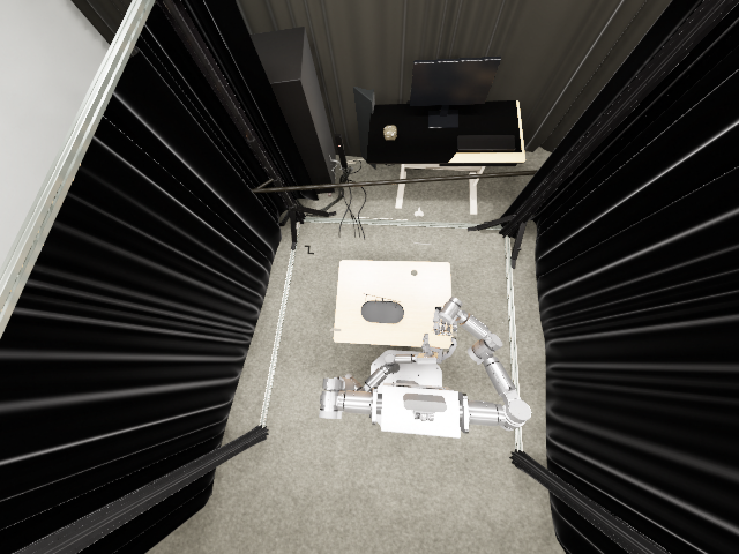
Let me know the depth of the black peg stand @ (385, 311). Reply in plain English.

Looks like 1.93 metres.

I want to know how far the spot at pixel (371, 192) is from the camera. Reply in plain English.

It's roughly 2.98 metres from the lens.

What's the camera-distance offset of the spot at pixel (552, 283) beyond the spot at pixel (188, 417)? Reply in plain English.

The spot at pixel (552, 283) is farther by 0.44 metres.

